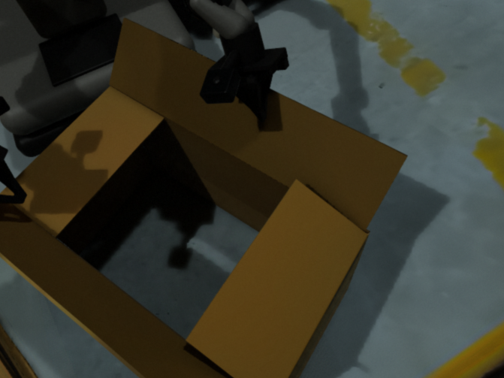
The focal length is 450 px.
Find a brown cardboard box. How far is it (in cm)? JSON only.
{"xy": [325, 201], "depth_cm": 66.3}
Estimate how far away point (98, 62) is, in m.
1.042
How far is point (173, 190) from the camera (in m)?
1.087
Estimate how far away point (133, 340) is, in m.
0.531
